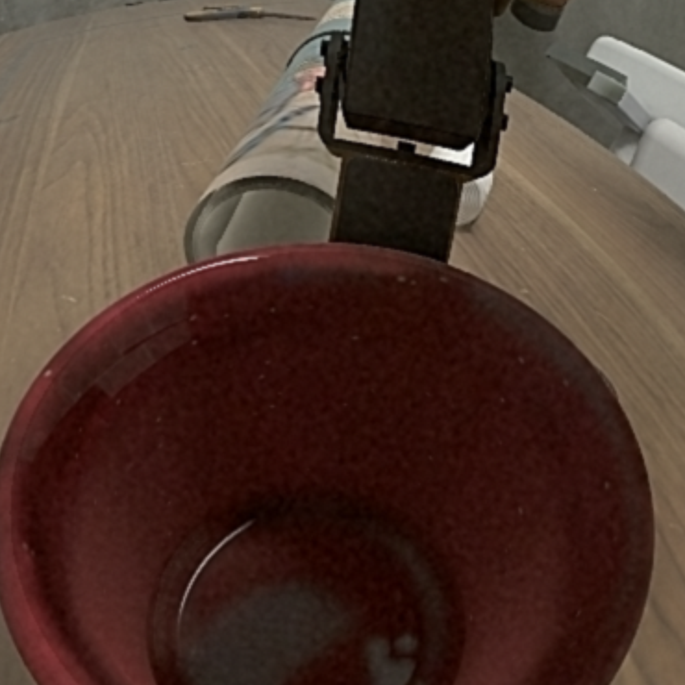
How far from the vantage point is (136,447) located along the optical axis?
0.315 ft

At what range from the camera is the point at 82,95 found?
424 millimetres

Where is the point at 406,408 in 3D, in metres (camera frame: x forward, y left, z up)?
(0.117, -0.014, -0.014)

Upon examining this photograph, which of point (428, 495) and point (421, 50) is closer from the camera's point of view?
point (421, 50)

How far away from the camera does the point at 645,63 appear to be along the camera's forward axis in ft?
2.01

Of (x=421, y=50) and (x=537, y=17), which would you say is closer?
(x=421, y=50)

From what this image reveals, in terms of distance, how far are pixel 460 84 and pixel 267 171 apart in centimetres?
7.9

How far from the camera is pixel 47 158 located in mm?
321

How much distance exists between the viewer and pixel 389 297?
0.10 m

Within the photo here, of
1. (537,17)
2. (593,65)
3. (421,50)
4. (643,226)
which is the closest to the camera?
(421,50)

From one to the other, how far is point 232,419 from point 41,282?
154 millimetres

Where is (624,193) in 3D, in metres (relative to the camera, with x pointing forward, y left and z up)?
(0.318, -0.183, 0.093)

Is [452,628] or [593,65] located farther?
[593,65]

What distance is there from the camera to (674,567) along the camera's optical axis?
14.2 centimetres

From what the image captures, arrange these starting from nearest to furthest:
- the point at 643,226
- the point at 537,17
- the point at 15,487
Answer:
the point at 15,487
the point at 643,226
the point at 537,17

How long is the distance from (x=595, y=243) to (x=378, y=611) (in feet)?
0.72

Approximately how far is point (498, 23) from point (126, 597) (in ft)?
4.51

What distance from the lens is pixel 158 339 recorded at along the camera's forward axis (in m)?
0.09

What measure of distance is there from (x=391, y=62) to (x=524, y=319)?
5.4 cm

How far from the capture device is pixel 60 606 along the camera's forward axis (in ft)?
0.18

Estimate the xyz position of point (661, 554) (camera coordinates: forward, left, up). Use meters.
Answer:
(0.146, -0.102, -0.060)

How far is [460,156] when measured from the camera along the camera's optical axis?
0.827 ft

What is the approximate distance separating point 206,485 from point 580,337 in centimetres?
16.0
